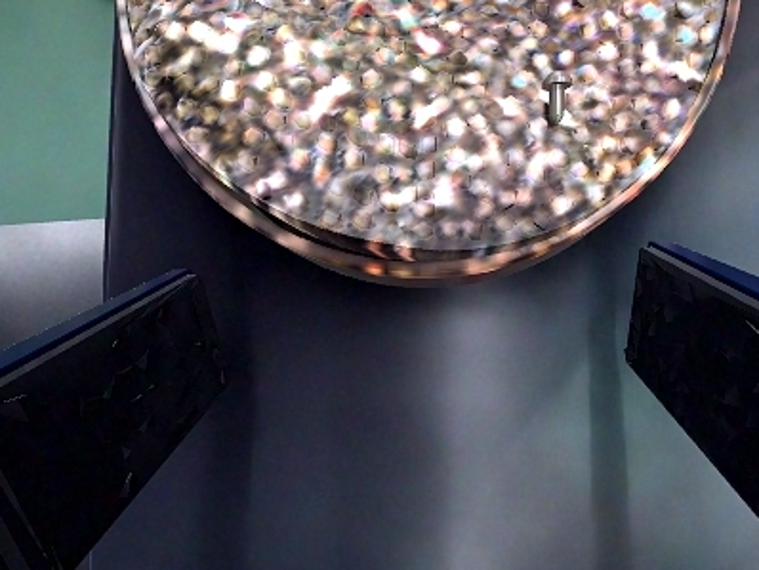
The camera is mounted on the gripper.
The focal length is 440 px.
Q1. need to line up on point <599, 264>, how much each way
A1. right 1.8 inches / up 0.2 inches

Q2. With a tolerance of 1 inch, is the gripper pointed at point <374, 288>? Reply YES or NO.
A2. YES

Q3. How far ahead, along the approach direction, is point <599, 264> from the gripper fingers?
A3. roughly 1.0 inches

